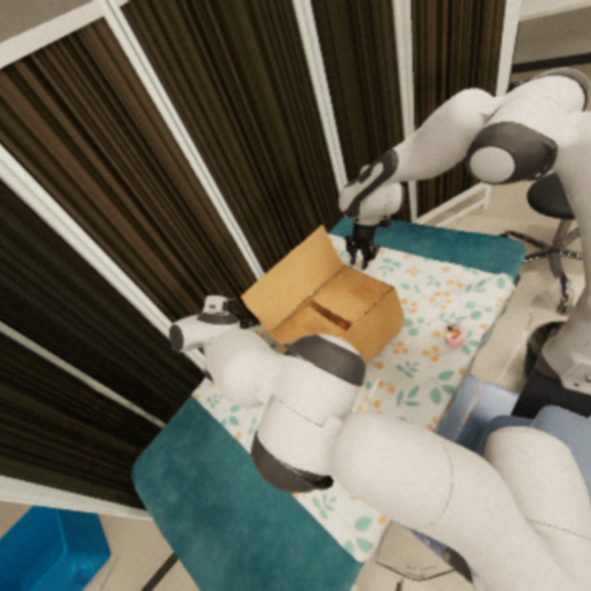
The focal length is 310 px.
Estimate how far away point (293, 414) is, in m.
0.40
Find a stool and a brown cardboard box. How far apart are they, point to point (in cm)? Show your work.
Stool: pixel (553, 191), depth ≈ 141.6 cm
Brown cardboard box: pixel (336, 285), depth ≈ 101.5 cm
Gap across the image ≈ 117.2 cm
Depth gap = 141.6 - 101.5 = 40.1 cm
Straight-line distance = √(gap across the image² + depth gap²) = √(117.2² + 40.1²) = 123.9 cm
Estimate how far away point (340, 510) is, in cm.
77.2
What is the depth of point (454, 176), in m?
1.86
